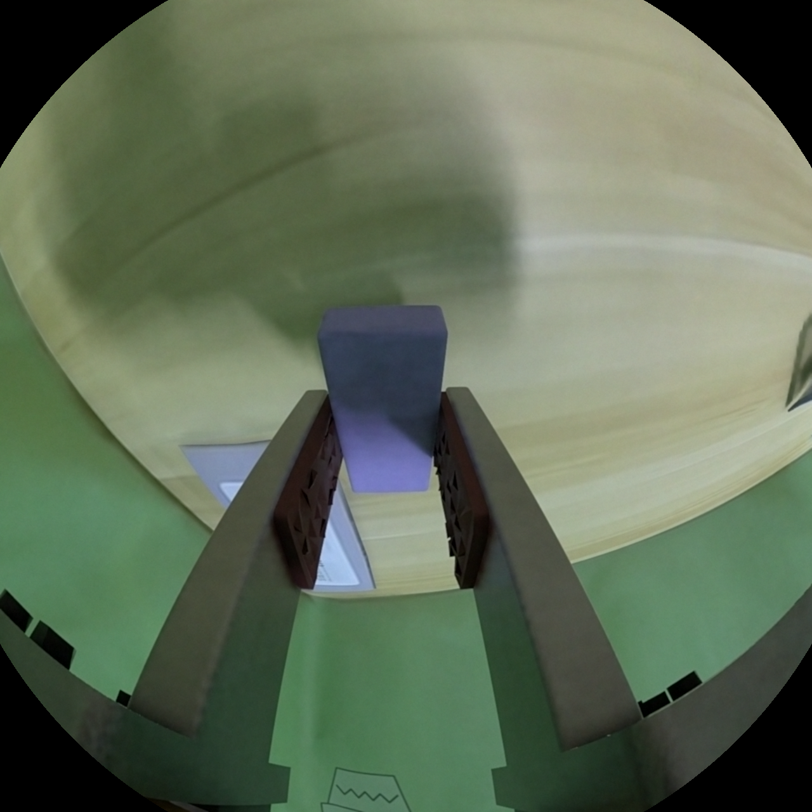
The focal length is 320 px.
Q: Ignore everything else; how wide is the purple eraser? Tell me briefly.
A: Maybe 20 millimetres.
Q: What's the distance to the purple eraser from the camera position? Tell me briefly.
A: Close to 72 millimetres.
